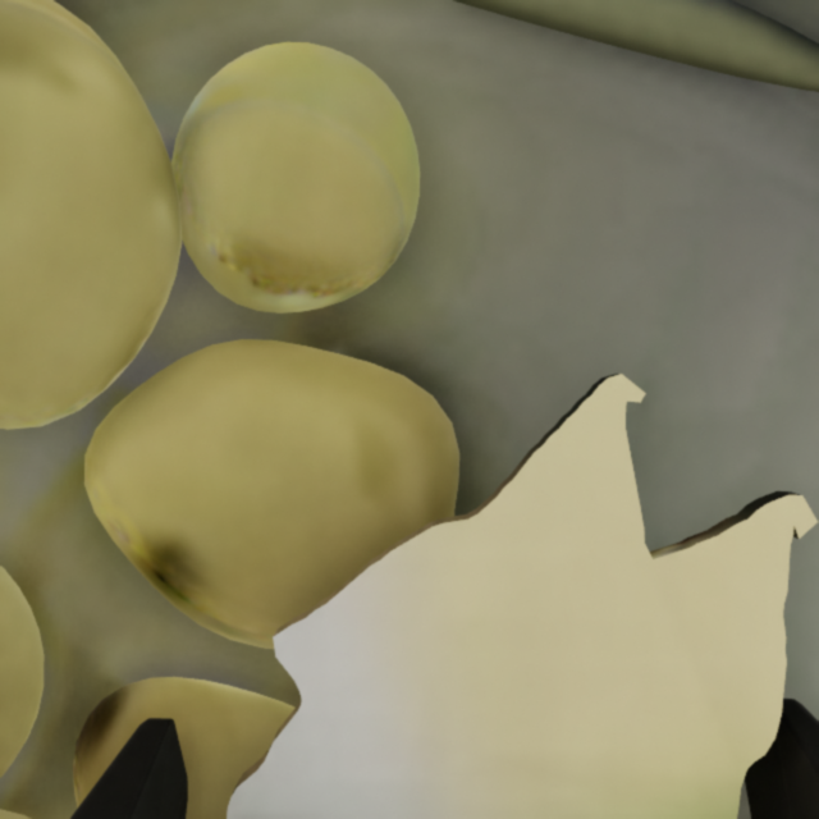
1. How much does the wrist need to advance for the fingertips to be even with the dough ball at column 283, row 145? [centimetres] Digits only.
4.6
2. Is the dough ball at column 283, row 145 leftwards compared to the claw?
yep
